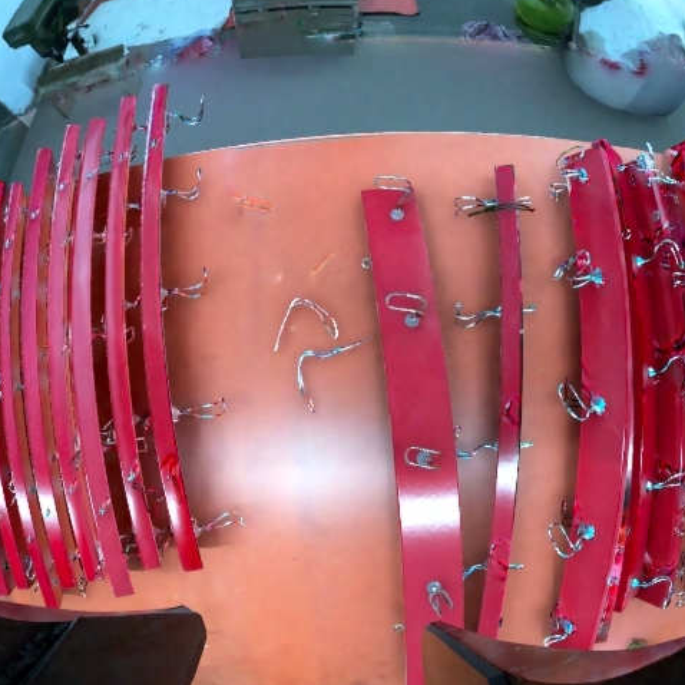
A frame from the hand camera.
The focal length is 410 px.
estimated depth of the spot at (x=86, y=187):
28.3 cm
deeper of the red rail at (x=614, y=452) and the spot at (x=155, y=634):
the red rail at (x=614, y=452)
the red bar at (x=424, y=414) z-depth:
26.6 cm
the spot at (x=90, y=439) distance from viewpoint:
25.5 cm
